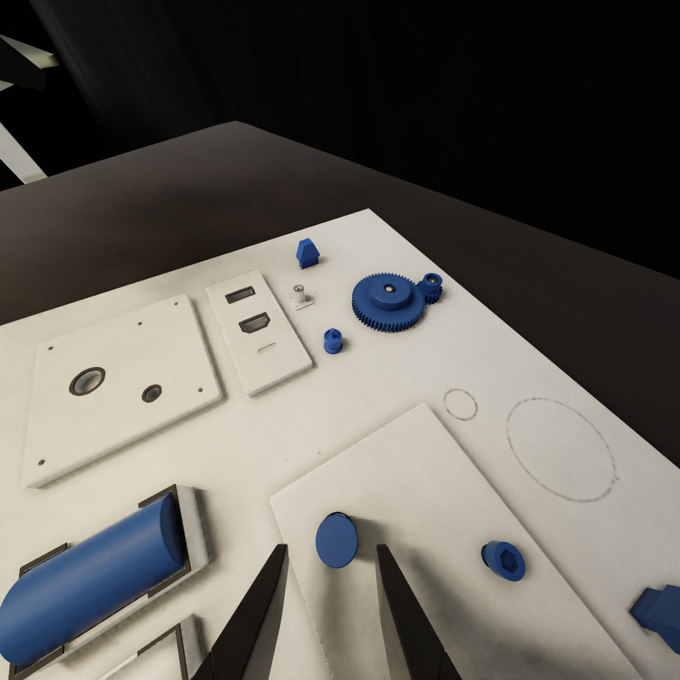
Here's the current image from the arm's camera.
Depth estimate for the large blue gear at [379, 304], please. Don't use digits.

two hundred seven millimetres

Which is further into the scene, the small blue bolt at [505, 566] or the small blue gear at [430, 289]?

the small blue gear

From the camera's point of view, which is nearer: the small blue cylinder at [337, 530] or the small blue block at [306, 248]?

the small blue cylinder

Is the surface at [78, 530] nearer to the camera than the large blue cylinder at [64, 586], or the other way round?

the large blue cylinder at [64, 586]

